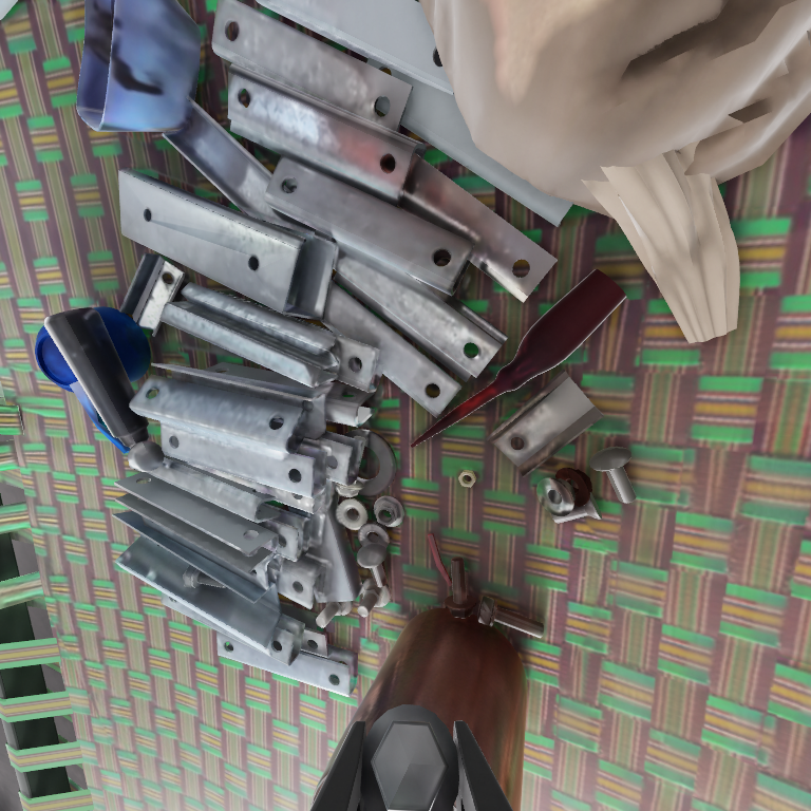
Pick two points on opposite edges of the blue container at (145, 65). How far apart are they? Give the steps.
True size ≈ 8.8 cm
Edge pixels: (81, 65), (199, 65)
Size in pixels = 199 − 81 = 118 px
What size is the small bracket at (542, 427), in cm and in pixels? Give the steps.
True size ≈ 6.6 cm
Edge pixels: (508, 458), (583, 392)
Size in pixels = √((583 − 508)² + (458 − 392)²) = 100 px
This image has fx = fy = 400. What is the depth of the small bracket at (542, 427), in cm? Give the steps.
Distance = focal length × true size ÷ size in pixels = 400 × 6.6 ÷ 100 = 26.4 cm
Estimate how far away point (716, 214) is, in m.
0.20
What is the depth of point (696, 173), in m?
0.16
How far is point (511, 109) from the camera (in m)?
0.13
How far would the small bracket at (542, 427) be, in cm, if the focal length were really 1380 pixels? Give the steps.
Distance = focal length × true size ÷ size in pixels = 1380 × 6.6 ÷ 100 = 91.1 cm
